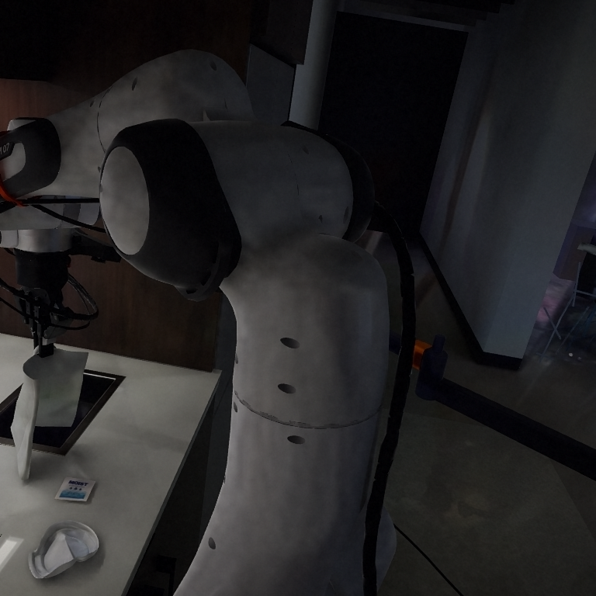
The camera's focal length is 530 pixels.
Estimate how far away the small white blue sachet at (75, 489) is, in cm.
90.1
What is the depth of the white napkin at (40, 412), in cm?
96.1
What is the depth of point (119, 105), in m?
0.427
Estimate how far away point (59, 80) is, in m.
1.084
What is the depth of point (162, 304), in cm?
123.9
